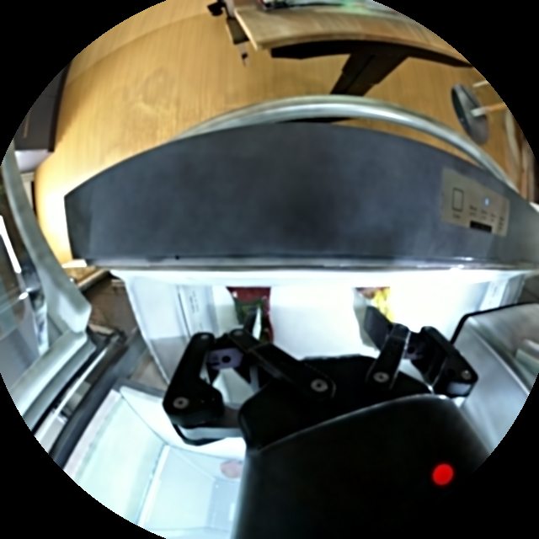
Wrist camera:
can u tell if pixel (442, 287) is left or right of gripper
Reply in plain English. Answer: Aligning the TCP with pixel (442, 287) requires a shift to the right.
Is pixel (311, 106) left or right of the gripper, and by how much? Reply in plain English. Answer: Lining my fingers up with pixel (311, 106) takes a sideways move of 0.002 meters to the right.
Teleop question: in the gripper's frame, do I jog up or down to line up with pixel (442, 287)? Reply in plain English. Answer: In gripper coordinates, the vertical direction toward pixel (442, 287) is down.
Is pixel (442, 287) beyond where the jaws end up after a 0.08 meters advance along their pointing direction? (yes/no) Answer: Yes
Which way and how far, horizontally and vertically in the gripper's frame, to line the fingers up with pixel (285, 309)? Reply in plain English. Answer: To center pixel (285, 309) on the tool axis, the gripper moves 0.018 meters to the left and 0.070 meters down.
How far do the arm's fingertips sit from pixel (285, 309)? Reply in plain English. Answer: Pixel (285, 309) sits 0.172 meters from the gripper's fingertips.
